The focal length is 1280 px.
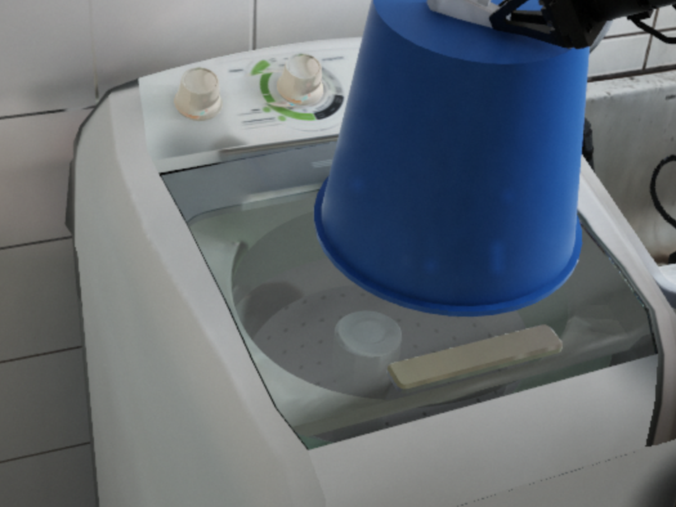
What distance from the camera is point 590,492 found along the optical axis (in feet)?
4.39

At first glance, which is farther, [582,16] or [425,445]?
[425,445]

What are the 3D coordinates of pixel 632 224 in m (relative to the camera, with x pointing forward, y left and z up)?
(2.028, -0.472, 0.046)

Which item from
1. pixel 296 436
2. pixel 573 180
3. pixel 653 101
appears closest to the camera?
pixel 296 436

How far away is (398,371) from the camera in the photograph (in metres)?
1.21

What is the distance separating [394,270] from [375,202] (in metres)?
0.07

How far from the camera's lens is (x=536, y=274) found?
1285 millimetres

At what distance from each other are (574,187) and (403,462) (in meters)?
0.33

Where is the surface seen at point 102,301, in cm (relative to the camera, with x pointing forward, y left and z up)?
(149.3, 27.3, -5.6)

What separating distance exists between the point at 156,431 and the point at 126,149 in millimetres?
321

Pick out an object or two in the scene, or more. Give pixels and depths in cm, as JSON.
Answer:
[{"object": "clear washing machine lid", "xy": [240, 220], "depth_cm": 136.7}, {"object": "beige washing machine dial", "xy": [296, 76], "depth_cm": 148.4}, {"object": "blue bucket", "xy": [451, 110], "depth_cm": 115.6}]

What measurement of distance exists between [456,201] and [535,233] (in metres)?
0.10

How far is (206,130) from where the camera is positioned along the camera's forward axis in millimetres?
1464

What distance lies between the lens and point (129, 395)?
1.48 metres

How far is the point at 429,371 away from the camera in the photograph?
121.2cm

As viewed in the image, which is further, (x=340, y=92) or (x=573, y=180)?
(x=340, y=92)

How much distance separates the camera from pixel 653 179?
184.8cm

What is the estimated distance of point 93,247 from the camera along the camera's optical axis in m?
1.49
